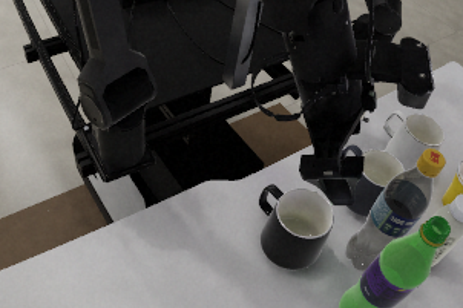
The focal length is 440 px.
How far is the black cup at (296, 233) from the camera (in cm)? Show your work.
Physical size ~ 11.6 cm
Endpoints: (296, 188), (296, 269)
Apparent size = 269 - 188 = 81 px
Distance from the camera = focal length * physical size / apparent size = 440 * 11.6 / 81 = 63.0 cm
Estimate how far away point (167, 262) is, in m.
0.567
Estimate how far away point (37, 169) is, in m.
1.399
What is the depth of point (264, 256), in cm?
60.7
